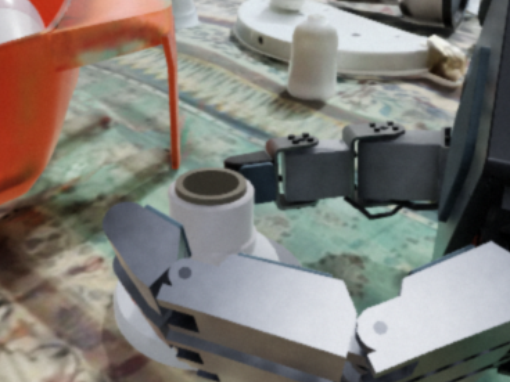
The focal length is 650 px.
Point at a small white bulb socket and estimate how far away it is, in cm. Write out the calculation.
Location: (305, 58)
Opposite edges: (310, 99), (317, 13)
Apparent span = sqrt((317 - 310)^2 + (99 - 13)^2) = 86 px
True span: about 7.1 cm
Distance = focal length * true span / apparent span = 650 * 7.1 / 86 = 53.7 cm
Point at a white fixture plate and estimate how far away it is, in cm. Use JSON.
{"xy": [363, 46], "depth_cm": 60.3}
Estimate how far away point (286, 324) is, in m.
0.183
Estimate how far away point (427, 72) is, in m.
0.602
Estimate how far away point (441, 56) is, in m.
0.581
